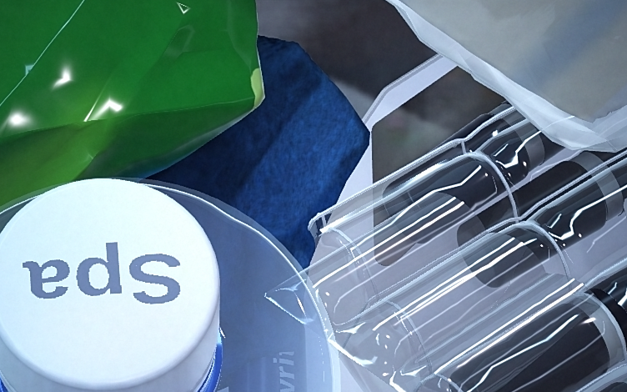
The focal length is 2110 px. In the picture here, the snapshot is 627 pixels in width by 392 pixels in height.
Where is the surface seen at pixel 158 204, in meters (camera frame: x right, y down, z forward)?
(-0.020, 0.001, 0.273)

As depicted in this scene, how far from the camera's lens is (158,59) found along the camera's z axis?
0.436m

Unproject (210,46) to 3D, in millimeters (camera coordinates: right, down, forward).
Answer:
(-22, -31, 441)

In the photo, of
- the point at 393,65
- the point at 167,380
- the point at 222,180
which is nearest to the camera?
the point at 167,380

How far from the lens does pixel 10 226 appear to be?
10.61 inches

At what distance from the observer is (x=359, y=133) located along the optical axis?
0.518m

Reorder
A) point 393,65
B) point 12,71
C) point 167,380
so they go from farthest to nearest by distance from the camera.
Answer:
point 393,65 → point 12,71 → point 167,380

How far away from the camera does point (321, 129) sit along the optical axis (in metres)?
0.509

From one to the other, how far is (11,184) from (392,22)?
158 mm

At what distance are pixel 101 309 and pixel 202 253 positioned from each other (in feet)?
0.049

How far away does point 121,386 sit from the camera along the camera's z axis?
0.857 ft

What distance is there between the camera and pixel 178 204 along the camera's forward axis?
0.273 metres

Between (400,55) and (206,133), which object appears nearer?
(206,133)

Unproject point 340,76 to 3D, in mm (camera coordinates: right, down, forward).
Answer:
(7, -31, 553)

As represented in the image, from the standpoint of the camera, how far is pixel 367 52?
55.8 centimetres

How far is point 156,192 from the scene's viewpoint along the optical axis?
27.4cm

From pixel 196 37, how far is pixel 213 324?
179mm

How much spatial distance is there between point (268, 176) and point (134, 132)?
0.066 m

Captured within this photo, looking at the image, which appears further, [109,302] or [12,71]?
[12,71]

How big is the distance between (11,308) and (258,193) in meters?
0.230

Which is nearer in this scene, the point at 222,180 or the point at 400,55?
the point at 222,180

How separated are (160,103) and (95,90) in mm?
14

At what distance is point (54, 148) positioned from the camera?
43.3 centimetres
